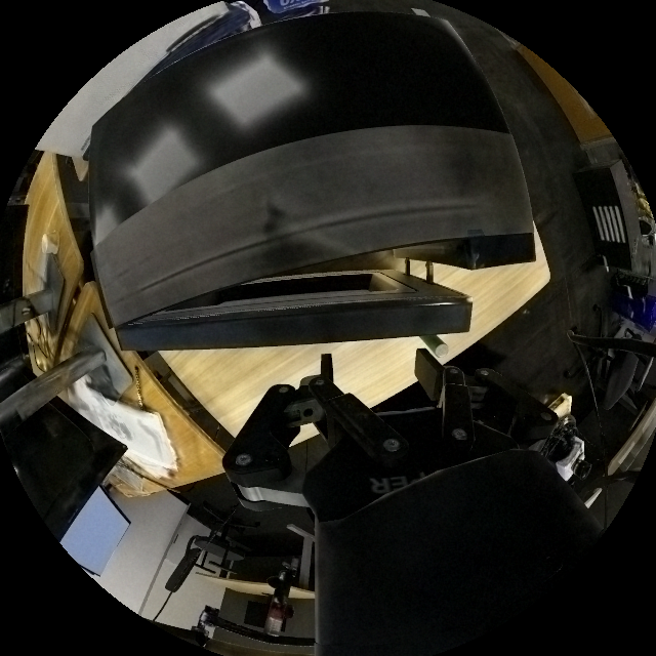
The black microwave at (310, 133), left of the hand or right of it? Left.
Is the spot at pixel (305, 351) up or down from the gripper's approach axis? Down.
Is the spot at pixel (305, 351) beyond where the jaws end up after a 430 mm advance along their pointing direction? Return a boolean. False
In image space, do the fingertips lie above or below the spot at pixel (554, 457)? Above.
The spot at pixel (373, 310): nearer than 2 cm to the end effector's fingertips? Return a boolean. False
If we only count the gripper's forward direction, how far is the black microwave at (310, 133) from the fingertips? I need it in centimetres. 0.9 cm.
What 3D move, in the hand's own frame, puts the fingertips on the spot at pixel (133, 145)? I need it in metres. Left 0.219 m, up 0.205 m and forward 0.014 m.
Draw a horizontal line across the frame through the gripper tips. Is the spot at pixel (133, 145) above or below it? Above.
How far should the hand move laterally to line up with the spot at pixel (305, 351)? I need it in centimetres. Left 7.4 cm.
